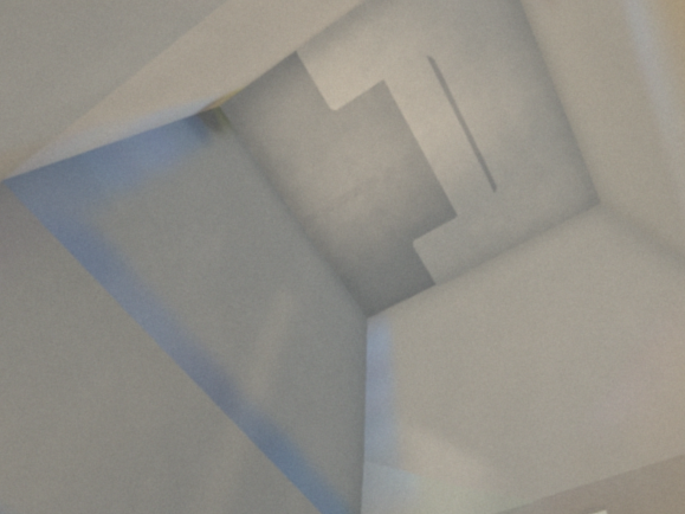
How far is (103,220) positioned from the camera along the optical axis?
8.1 cm

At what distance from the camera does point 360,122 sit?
6.31 inches

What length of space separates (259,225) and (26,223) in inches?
3.03

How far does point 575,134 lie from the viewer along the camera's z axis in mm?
156

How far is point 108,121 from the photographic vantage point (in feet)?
0.24

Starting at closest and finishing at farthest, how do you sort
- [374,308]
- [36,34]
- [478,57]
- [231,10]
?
1. [36,34]
2. [231,10]
3. [478,57]
4. [374,308]

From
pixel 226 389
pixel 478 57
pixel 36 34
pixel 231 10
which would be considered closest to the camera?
pixel 36 34

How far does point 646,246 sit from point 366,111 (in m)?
0.10

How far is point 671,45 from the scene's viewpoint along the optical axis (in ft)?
0.27

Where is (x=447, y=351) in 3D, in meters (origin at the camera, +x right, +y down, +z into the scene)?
(0.034, 0.030, 0.143)

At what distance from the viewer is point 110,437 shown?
0.06 meters

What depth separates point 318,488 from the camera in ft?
0.32

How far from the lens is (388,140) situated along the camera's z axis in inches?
6.37

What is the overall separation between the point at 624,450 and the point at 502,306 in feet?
0.21

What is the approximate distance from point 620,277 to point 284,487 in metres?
0.11

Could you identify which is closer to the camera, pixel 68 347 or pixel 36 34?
pixel 36 34

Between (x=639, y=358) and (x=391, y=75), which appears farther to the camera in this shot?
(x=391, y=75)

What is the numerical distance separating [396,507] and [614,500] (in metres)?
0.05

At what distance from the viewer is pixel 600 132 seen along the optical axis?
133 millimetres

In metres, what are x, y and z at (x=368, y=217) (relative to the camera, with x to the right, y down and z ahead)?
(0.010, -0.015, 0.173)

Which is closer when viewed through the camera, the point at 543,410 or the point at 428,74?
the point at 543,410

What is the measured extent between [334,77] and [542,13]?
0.06 meters

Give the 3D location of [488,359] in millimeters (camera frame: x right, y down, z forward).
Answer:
(42, 30, 129)
